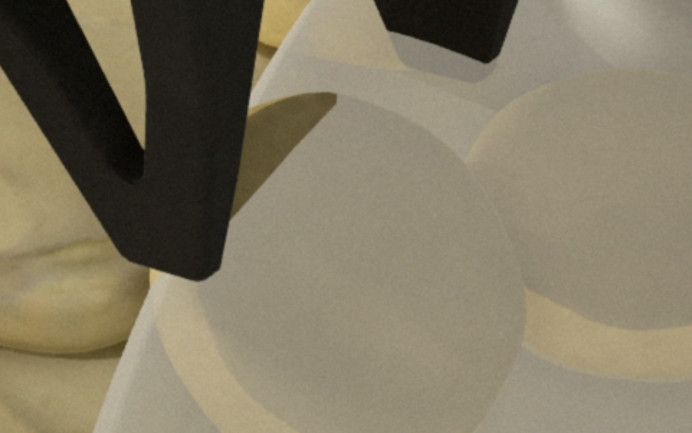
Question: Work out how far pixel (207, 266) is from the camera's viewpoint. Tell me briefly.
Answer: The camera is 45.0 cm from pixel (207, 266).

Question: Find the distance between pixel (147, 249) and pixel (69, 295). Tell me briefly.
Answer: Roughly 2.8 cm in a straight line.

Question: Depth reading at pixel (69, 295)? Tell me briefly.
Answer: 47.9 cm.

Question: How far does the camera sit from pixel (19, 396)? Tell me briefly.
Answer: Approximately 48.1 cm.

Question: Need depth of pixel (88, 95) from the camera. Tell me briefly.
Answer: That's 44.7 cm.

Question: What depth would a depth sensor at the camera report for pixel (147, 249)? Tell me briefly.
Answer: Its depth is about 45.4 cm.

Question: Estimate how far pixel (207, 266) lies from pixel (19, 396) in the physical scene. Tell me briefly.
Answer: Estimated: 4.4 cm.

